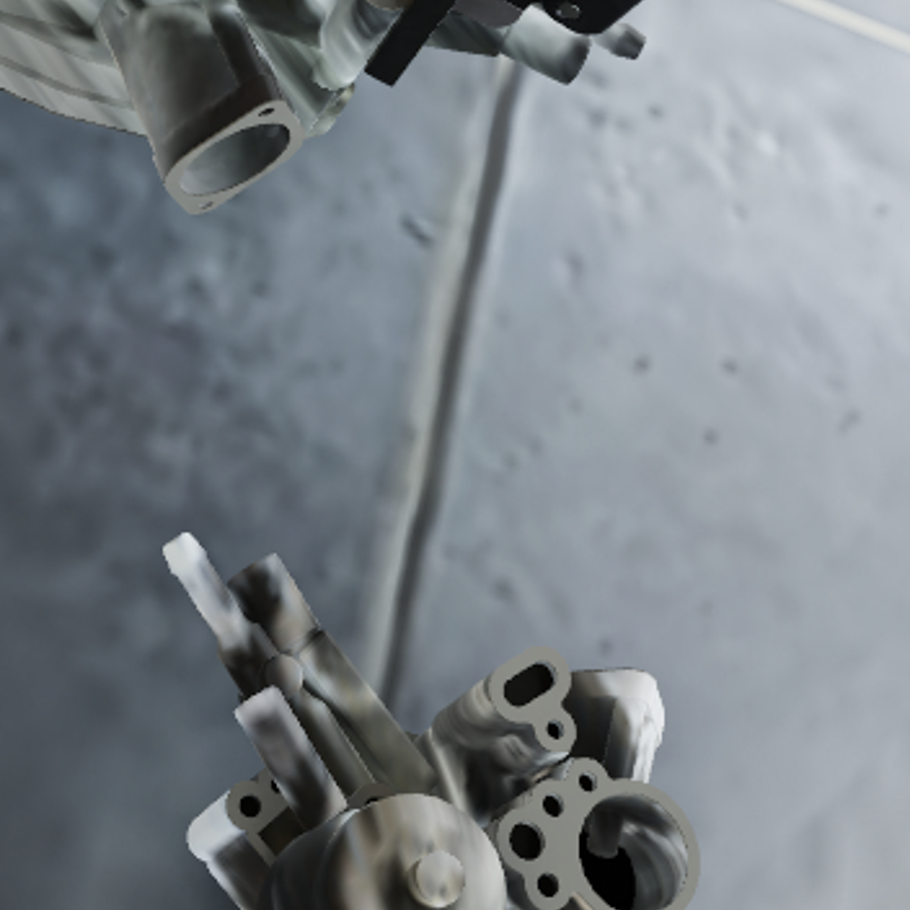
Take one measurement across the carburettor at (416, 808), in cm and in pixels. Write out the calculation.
Real size ≈ 9.1 cm
Opposite edges: (189, 828), (656, 787)
Size in pixels = √((656 - 189)² + (828 - 787)²) = 469 px
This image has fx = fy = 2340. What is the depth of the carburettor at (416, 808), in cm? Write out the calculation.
Distance = focal length · real size / size in pixels = 2340 · 9.1 / 469 = 45.4 cm
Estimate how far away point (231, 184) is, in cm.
48.1
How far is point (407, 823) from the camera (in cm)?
41.1
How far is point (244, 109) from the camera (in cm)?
44.9
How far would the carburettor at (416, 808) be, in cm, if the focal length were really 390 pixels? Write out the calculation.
Distance = focal length · real size / size in pixels = 390 · 9.1 / 469 = 7.6 cm
